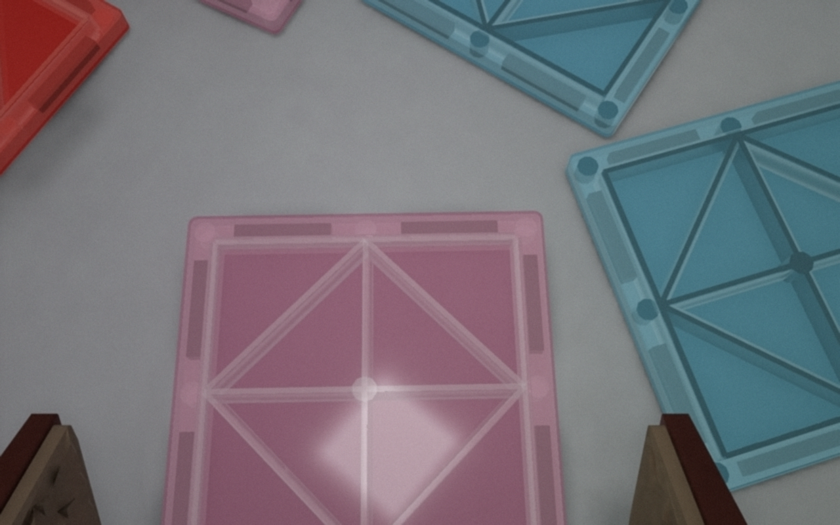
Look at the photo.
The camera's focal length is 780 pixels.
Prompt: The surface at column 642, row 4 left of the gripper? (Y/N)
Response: N

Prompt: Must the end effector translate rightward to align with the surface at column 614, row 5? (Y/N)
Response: Y

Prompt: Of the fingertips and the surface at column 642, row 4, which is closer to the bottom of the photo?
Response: the fingertips

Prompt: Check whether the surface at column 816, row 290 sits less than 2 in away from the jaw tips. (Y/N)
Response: N

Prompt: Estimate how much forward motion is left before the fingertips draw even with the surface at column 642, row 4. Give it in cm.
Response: ~11.0 cm

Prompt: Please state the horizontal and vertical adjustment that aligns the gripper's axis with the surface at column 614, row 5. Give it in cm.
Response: 5.3 cm right; 4.1 cm up

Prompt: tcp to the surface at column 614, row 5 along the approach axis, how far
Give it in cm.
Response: ~10.9 cm

